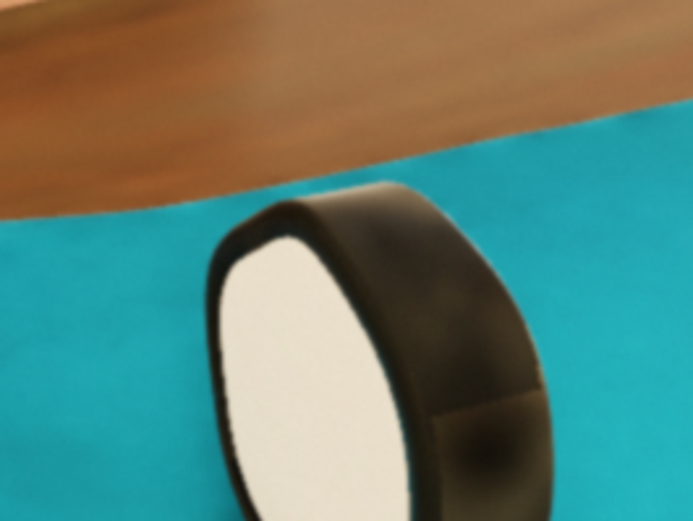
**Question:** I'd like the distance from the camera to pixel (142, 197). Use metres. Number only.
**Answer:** 0.232

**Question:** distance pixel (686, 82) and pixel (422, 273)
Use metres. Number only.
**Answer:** 0.135

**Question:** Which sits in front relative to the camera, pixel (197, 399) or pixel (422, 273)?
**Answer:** pixel (422, 273)

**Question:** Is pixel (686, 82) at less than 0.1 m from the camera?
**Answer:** No.

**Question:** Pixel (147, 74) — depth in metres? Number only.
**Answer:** 0.263

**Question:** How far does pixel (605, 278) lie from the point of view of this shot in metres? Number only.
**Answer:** 0.215

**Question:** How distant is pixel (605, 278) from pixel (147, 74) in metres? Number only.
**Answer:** 0.084

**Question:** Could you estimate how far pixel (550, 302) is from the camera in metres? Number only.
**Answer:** 0.210

